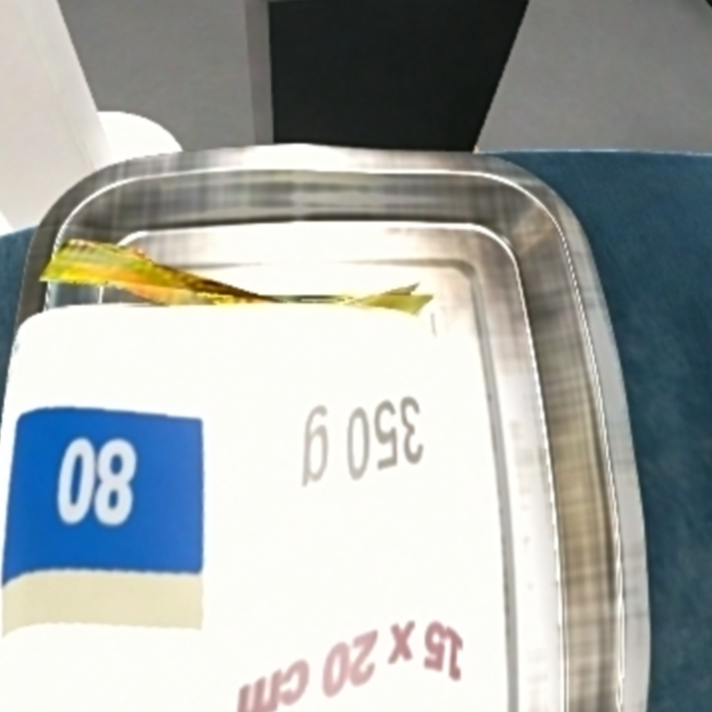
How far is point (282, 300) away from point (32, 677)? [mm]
95
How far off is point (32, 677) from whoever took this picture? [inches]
3.2
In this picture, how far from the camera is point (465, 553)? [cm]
10.3
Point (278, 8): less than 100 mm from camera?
No
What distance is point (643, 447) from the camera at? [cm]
18.4
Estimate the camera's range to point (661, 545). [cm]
17.2
